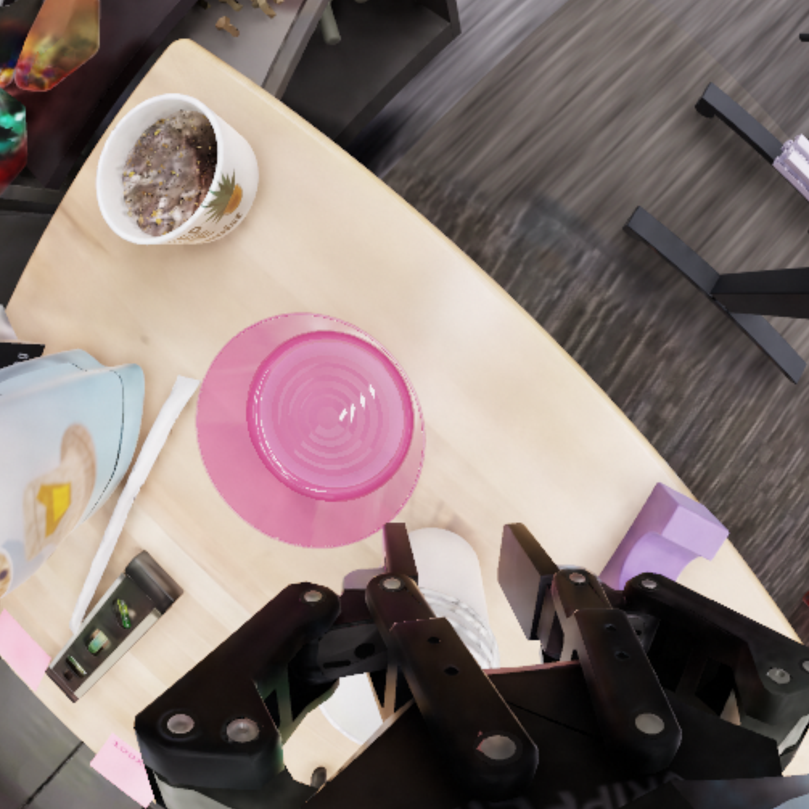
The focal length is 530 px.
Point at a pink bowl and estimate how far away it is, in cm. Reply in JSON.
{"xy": [301, 417], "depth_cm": 30.1}
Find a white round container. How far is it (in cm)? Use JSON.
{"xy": [221, 195], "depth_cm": 23.8}
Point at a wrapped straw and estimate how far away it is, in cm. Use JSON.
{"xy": [137, 476], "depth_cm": 32.6}
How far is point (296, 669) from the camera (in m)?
0.113
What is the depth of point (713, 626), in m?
0.096
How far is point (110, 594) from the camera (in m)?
0.353
